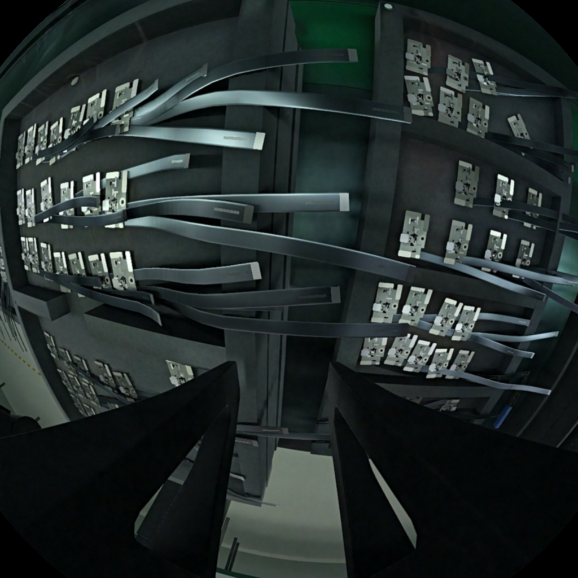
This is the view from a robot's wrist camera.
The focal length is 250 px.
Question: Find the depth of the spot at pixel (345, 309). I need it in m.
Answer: Approximately 0.214 m.

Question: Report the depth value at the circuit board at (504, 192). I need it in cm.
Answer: Approximately 14.8 cm.

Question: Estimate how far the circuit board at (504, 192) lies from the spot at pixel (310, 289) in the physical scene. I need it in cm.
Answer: Estimated: 20.1 cm.

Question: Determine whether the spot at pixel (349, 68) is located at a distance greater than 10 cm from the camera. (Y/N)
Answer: Y

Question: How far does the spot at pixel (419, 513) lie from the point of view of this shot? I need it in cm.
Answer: Estimated at 1.8 cm.

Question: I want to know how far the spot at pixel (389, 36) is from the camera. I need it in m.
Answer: The depth is 0.112 m.

